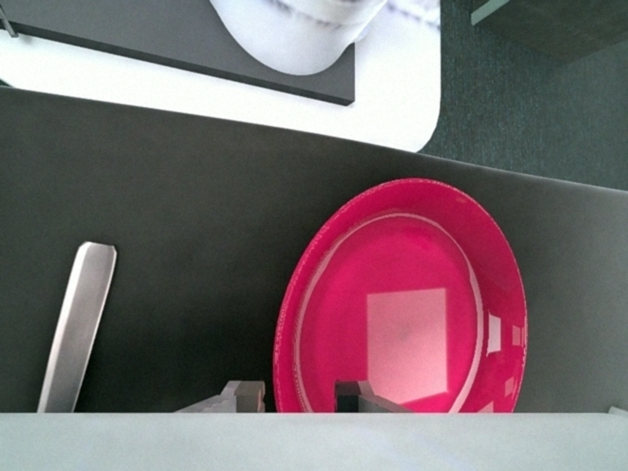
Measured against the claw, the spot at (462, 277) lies right.
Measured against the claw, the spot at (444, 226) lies right.
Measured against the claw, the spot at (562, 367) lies right.
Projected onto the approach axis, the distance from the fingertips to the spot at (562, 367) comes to 0.150 metres.
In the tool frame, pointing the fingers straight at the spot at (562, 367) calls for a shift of 0.221 metres right and 0.039 metres down.
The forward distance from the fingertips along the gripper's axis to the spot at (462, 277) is 0.089 metres.
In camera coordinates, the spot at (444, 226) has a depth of 0.228 metres.
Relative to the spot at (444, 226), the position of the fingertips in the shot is lower.
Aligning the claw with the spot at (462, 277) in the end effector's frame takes 0.109 metres right and 0.044 metres up.
